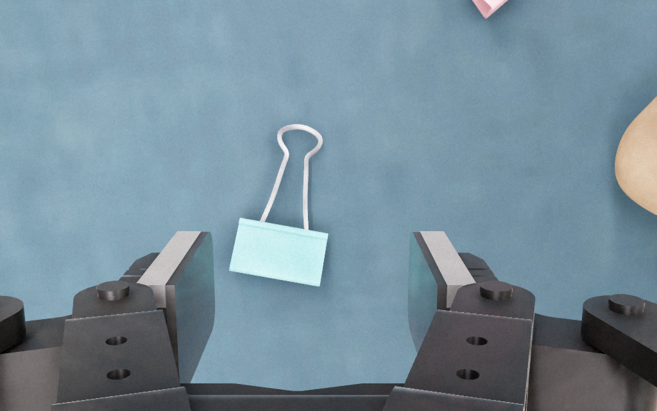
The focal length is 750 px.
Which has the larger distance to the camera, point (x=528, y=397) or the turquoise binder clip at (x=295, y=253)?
the turquoise binder clip at (x=295, y=253)
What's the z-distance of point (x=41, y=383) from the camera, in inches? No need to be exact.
~4 in
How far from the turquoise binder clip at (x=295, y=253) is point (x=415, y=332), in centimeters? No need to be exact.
~11 cm
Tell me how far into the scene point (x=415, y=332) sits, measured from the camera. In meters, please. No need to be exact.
~0.15 m
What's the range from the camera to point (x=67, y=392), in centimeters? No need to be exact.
~8 cm
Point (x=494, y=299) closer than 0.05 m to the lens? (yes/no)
no
